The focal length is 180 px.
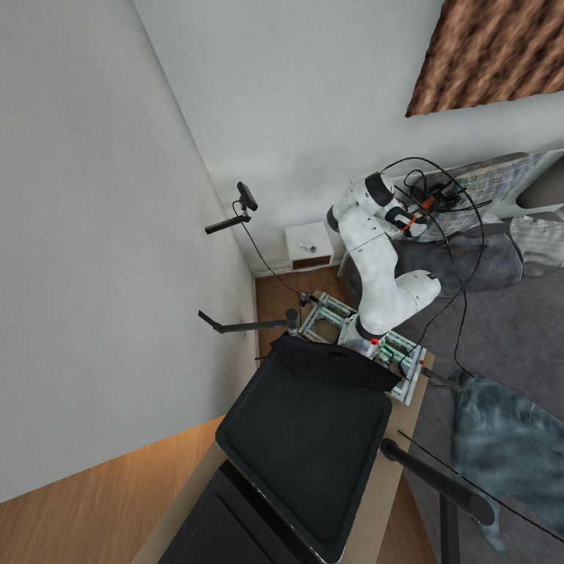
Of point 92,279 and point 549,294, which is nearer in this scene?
point 92,279

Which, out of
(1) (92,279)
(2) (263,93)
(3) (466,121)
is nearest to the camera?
(1) (92,279)

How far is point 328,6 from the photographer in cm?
59.6

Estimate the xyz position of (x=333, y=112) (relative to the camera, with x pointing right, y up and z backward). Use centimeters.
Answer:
(23.5, 77.8, -83.5)

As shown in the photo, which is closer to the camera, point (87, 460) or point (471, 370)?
point (87, 460)

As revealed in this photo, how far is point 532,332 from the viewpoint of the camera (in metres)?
1.019

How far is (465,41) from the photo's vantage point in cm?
68.4

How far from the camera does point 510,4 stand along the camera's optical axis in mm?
623

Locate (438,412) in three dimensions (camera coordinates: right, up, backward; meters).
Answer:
(0.781, -0.649, -0.904)

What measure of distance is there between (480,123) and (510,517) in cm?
174.5

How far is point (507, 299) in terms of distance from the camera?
3.649 ft

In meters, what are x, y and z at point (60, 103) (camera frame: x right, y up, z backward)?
(-0.371, 0.299, -0.304)

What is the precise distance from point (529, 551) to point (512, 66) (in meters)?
1.868

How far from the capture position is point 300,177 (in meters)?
1.076

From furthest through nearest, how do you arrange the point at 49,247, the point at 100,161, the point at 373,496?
the point at 373,496
the point at 100,161
the point at 49,247

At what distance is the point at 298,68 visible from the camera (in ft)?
2.315

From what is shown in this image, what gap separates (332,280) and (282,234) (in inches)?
29.12

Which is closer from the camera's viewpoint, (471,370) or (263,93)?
(263,93)

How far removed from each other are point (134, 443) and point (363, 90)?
4.476 feet

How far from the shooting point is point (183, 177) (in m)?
0.695

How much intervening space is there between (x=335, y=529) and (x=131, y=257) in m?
0.847

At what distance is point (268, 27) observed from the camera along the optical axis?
2.024 feet

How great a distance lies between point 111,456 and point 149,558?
2.138ft
